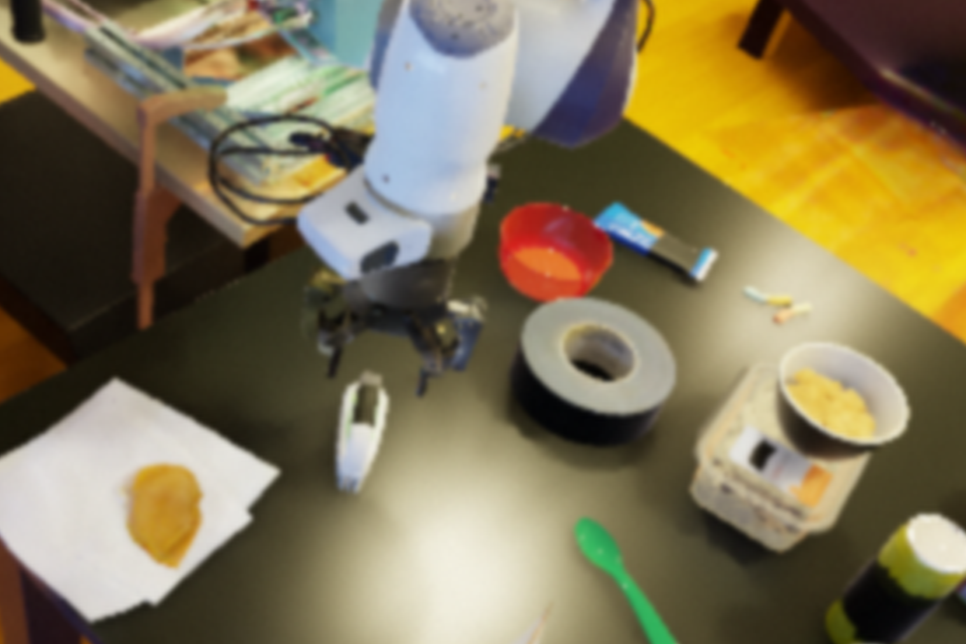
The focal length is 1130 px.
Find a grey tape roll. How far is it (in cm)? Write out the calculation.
Position in the image: (586, 330)
Endpoints: (521, 337), (660, 407)
Size in the image = √((660 − 521)² + (407 − 337)²) = 156 px
Actual size ≈ 14.7 cm
Distance = focal length × actual size ÷ size in the image = 1130 × 14.7 ÷ 156 = 106.5 cm
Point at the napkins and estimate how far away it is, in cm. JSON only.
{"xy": [68, 502], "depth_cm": 93.2}
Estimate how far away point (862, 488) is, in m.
1.110
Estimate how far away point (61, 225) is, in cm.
188.6
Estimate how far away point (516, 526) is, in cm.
100.4
